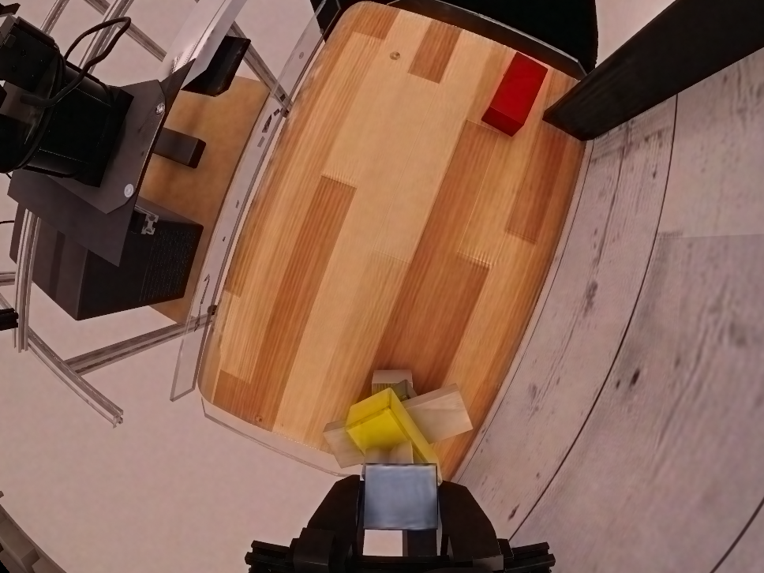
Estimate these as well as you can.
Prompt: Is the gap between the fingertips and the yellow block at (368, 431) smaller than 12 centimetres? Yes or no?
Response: yes

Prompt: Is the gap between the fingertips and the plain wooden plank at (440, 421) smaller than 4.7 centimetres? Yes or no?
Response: no

